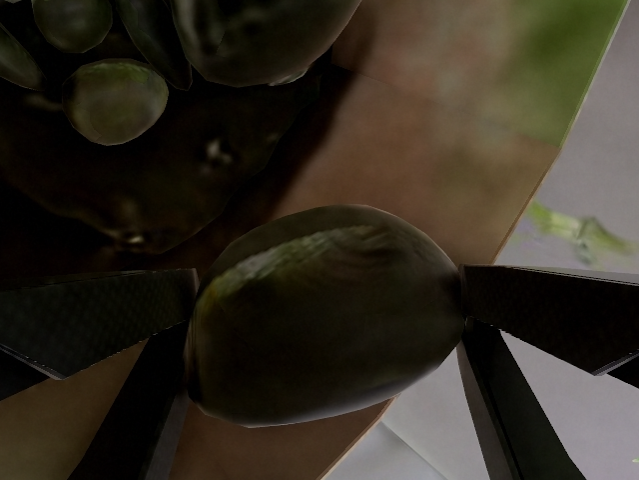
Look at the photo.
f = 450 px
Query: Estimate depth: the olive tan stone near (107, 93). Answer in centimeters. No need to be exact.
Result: About 9 cm.
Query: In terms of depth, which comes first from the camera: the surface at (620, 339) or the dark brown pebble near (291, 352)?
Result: Looks like the surface at (620, 339).
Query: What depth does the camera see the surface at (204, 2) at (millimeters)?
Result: Roughly 83 mm.
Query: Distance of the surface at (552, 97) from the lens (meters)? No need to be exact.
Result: It's 0.11 m away.
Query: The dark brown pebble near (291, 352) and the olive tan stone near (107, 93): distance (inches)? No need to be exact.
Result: I get 3 in.
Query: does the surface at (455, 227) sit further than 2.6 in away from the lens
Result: yep
